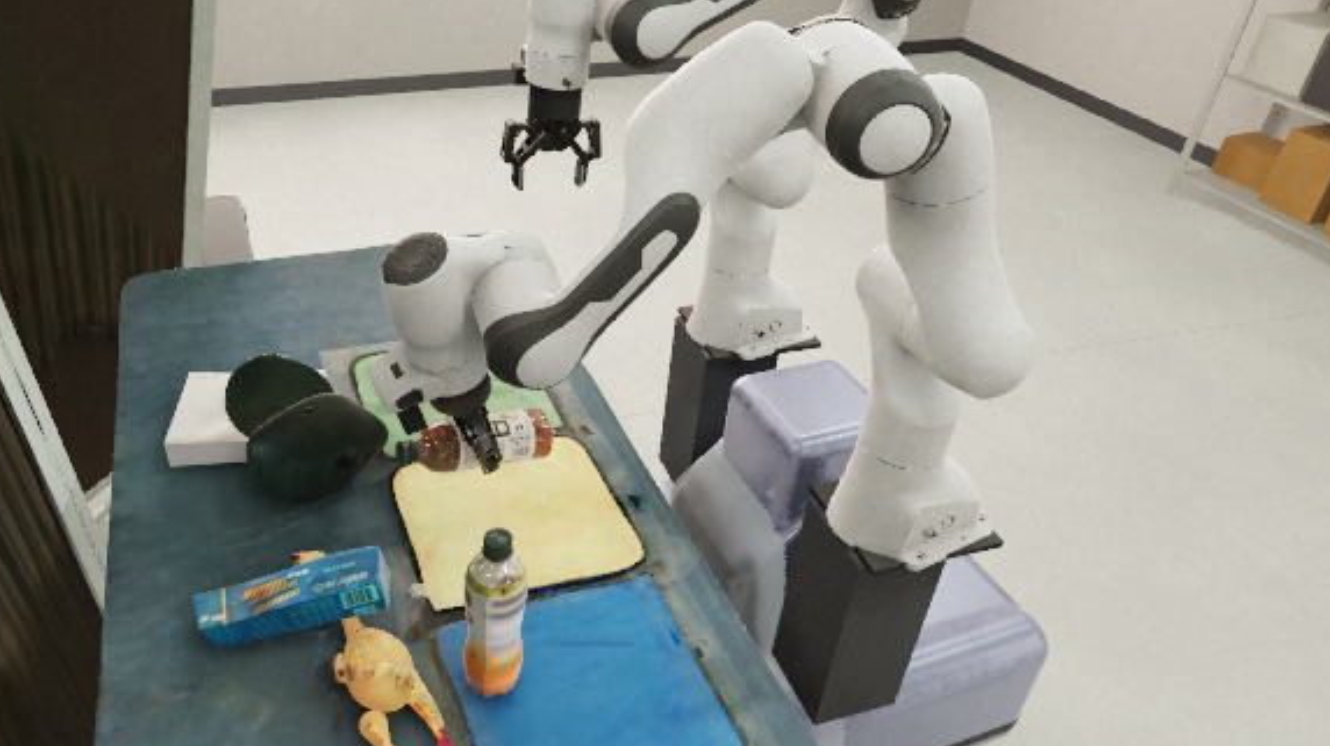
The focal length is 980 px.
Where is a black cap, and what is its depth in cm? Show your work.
Position in the image: (282, 426)
Edge pixels: (228, 383), (352, 478)
Apparent span = √((352 - 228)² + (478 - 383)²) = 156 px
Real span ≈ 21.9 cm
Distance = focal length · real span / apparent span = 980 · 21.9 / 156 = 137.6 cm
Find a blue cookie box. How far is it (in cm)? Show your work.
Position in the image: (319, 584)
Edge pixels: (197, 619), (390, 574)
Apparent span = √((390 - 197)² + (619 - 574)²) = 198 px
Real span ≈ 21.4 cm
Distance = focal length · real span / apparent span = 980 · 21.4 / 198 = 105.9 cm
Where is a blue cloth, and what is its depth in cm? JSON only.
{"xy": [612, 744], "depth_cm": 103.4}
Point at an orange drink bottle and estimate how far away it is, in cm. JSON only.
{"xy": [489, 582], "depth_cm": 98.1}
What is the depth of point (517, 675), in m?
1.07
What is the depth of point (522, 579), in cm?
99.5
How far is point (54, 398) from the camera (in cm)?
198.2
